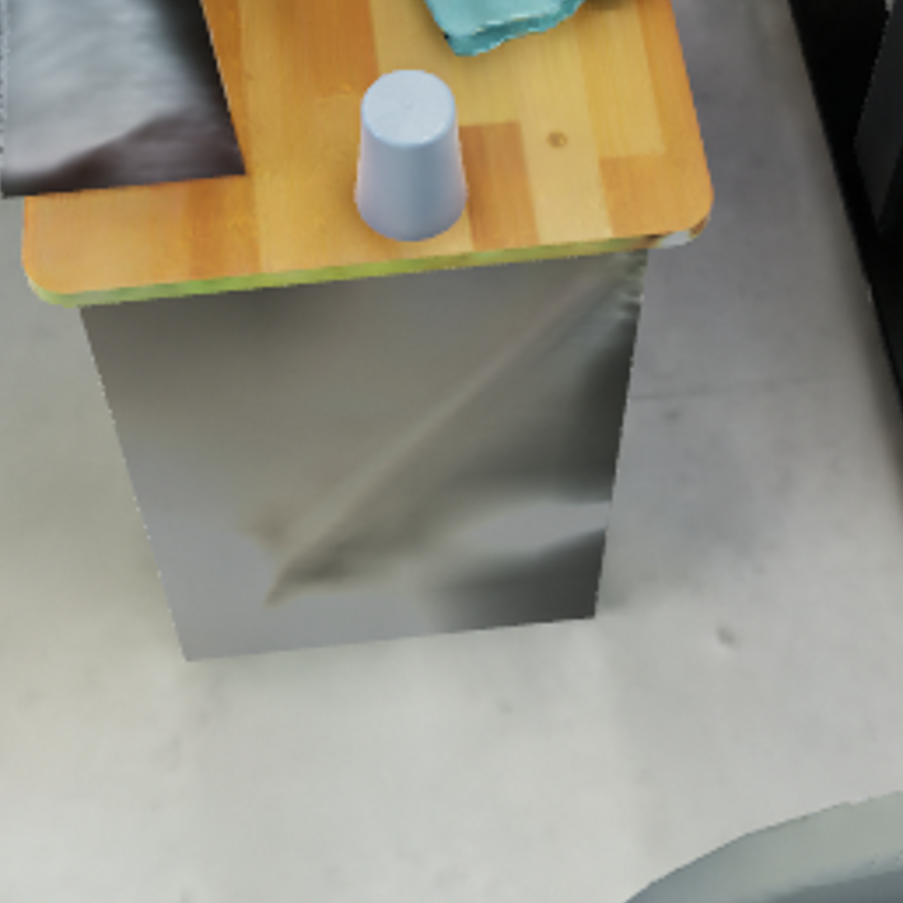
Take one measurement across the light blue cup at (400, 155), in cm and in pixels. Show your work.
Real size ≈ 4.2 cm
Opposite edges: (360, 155), (462, 155)
Size in the image = 462 − 360 = 102 px
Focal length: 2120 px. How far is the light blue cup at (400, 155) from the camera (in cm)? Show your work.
Distance = focal length × real size / size in the image = 2120 × 4.2 / 102 = 87.3 cm
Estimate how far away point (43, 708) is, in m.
1.379
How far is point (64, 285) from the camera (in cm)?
89.3
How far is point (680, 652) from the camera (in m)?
1.390
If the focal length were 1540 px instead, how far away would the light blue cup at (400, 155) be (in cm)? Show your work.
Distance = focal length × real size / size in the image = 1540 × 4.2 / 102 = 63.4 cm
